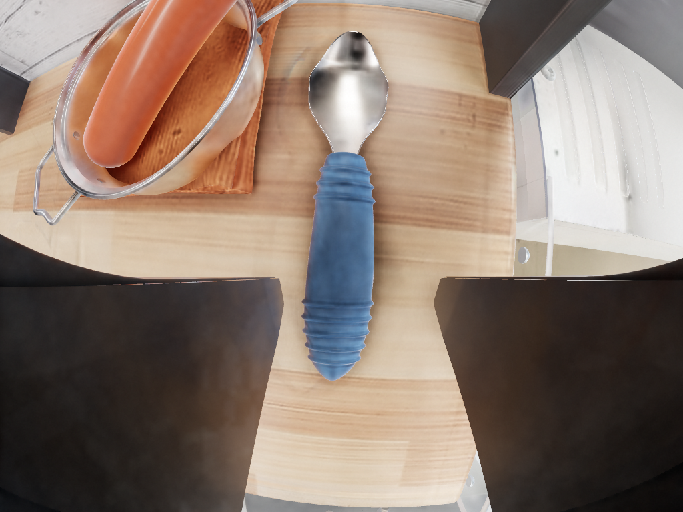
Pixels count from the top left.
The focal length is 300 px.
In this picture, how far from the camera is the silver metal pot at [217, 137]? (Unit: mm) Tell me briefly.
87 millimetres from the camera.
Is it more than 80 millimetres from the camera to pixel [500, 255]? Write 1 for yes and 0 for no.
1
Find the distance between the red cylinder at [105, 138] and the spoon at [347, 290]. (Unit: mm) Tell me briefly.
Just about 105 millimetres.
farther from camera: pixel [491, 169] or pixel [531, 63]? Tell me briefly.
Looks like pixel [491, 169].
